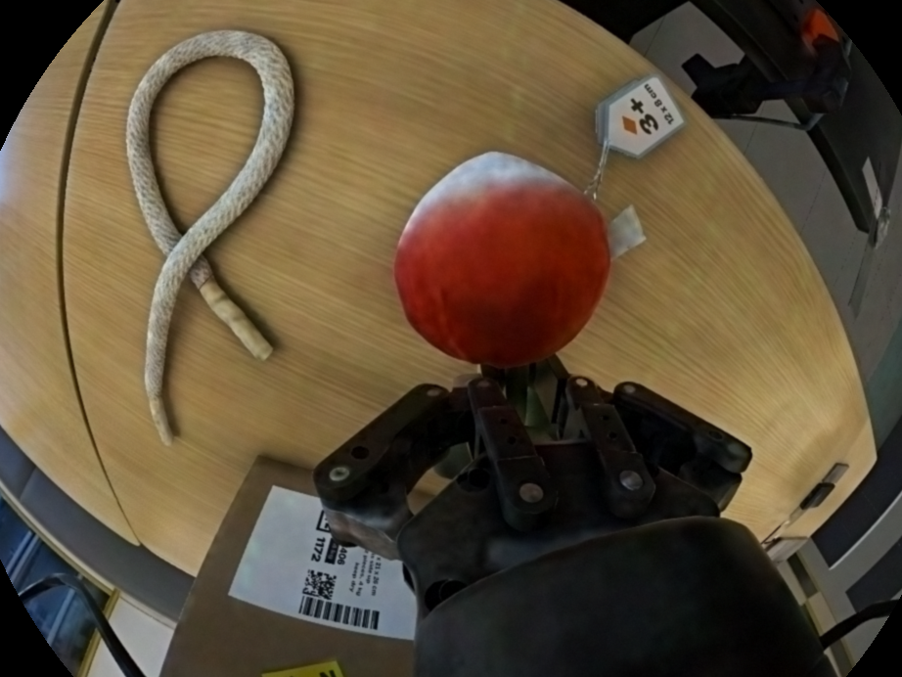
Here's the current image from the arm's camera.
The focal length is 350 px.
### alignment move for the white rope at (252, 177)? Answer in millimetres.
left by 134 mm and up by 100 mm

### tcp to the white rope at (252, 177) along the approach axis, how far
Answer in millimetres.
~17 mm

